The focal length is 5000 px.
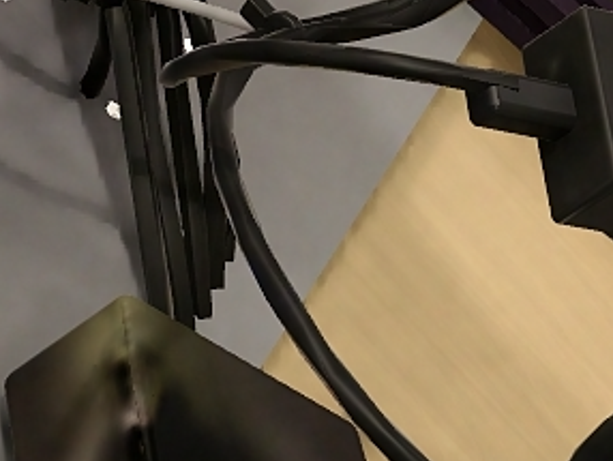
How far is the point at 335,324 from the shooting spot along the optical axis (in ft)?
4.108

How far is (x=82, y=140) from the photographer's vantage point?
1215mm

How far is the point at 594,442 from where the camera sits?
0.992 meters

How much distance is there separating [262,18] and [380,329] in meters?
0.234

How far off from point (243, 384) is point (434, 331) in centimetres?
15.5

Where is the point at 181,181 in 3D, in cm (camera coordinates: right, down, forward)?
(-3.0, -1.2, 119.3)

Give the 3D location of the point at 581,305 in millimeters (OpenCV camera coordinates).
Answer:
(73, 20, 1316)

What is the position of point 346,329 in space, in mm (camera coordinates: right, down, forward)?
(10, 25, 1254)

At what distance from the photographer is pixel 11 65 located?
1216 millimetres

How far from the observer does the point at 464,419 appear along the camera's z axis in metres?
1.261

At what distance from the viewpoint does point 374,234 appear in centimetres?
128.1

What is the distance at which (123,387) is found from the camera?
3.625 feet

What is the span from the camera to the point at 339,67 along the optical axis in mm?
927

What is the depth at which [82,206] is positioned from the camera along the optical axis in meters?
1.202
